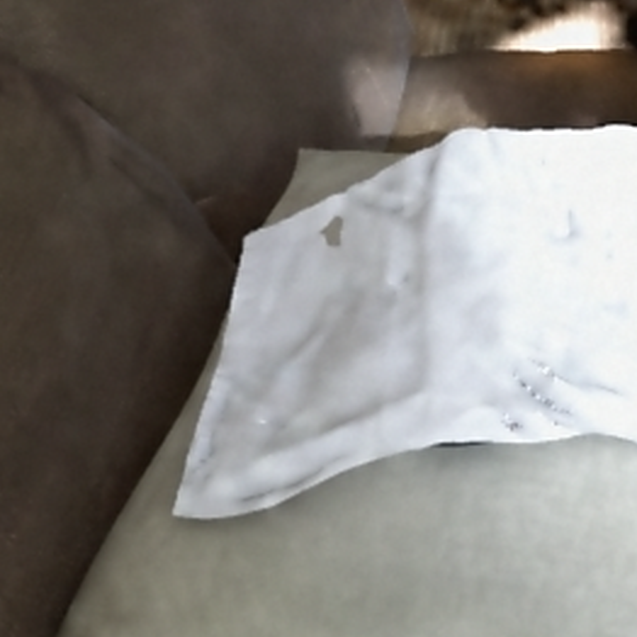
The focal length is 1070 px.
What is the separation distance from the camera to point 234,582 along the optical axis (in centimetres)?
47.9

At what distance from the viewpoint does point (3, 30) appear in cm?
71.1

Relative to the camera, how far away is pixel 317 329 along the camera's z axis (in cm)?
52.6

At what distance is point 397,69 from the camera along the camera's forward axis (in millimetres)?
1106

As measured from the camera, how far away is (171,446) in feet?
1.832

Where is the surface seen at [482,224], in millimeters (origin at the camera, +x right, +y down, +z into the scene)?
(78, -44, 506)

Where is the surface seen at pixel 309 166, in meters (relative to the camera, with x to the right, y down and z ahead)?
(-0.005, -0.101, 0.706)

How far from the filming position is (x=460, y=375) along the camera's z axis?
0.443 m

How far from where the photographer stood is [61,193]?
62.7cm

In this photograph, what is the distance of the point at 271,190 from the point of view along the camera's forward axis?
0.837 meters

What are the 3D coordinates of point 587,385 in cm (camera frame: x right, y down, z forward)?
(10.9, 2.7, 43.5)

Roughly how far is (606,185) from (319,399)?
0.180 metres

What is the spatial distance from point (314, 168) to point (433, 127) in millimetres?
432

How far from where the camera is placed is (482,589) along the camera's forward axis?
428 millimetres
